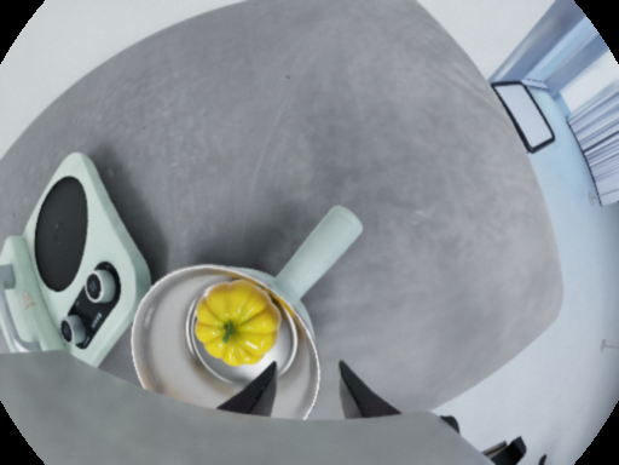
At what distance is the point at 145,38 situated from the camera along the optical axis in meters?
0.32

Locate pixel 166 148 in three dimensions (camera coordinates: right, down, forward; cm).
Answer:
(-19.2, -11.3, 27.2)

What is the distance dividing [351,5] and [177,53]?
34.8cm

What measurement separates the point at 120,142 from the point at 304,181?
0.29 metres

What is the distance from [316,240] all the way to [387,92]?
0.25 metres

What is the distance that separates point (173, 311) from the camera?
0.21 m

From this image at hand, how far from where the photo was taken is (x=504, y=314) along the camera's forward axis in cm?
24.8

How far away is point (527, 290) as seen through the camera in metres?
0.25

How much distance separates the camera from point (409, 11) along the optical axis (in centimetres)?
33.6

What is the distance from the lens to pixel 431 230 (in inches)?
10.35

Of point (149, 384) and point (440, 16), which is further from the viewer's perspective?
point (440, 16)

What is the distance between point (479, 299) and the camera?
0.25 m

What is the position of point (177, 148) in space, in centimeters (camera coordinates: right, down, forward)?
(-17.4, -11.0, 27.2)

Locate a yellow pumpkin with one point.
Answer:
(246, 325)

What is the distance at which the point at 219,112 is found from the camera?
0.28 metres

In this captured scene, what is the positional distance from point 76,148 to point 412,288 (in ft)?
1.90

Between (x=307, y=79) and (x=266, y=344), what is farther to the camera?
(x=307, y=79)

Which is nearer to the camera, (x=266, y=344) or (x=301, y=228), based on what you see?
(x=266, y=344)
